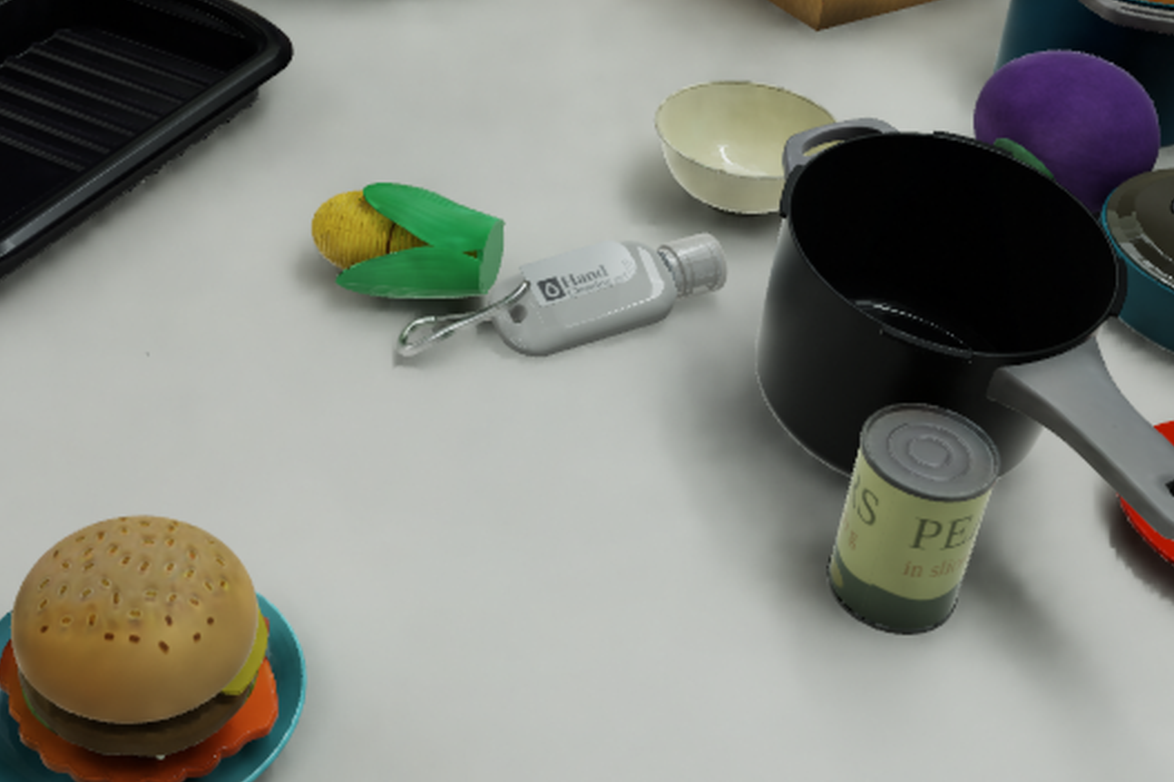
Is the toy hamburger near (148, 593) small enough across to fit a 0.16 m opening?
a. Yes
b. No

a

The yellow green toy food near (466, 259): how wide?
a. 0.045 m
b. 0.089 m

a

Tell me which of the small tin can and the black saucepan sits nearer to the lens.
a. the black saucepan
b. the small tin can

b

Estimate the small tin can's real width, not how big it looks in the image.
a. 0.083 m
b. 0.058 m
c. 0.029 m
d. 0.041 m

d

